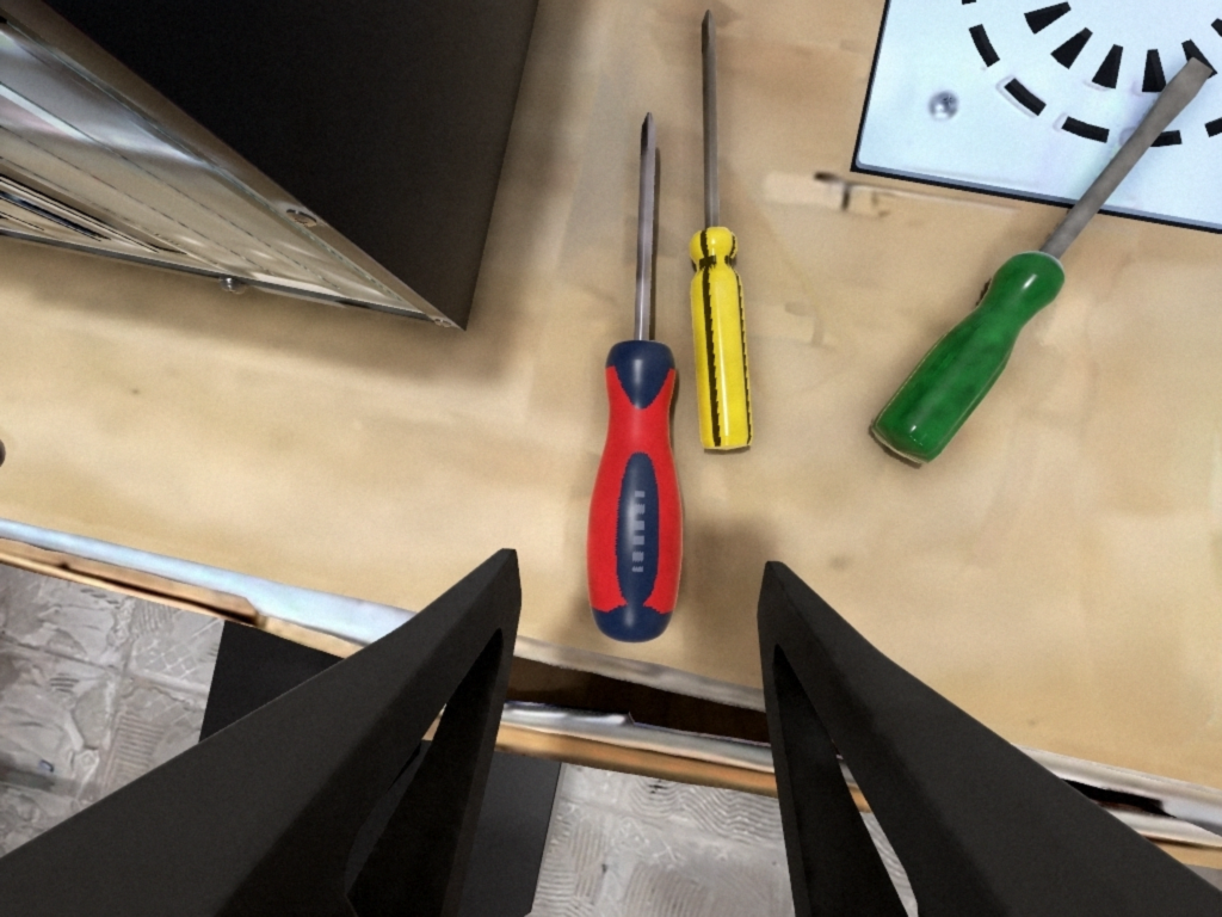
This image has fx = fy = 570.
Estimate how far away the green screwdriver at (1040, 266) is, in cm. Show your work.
Physical size ≈ 15.1 cm
Opposite edges: (895, 451), (1201, 62)
Apparent size = √((1201 - 895)² + (451 - 62)²) = 495 px
Depth = focal length · physical size / apparent size = 570 · 15.1 / 495 = 17.4 cm
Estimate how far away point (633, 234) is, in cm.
19.2
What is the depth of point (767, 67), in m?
0.19
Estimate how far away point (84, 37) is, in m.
0.07
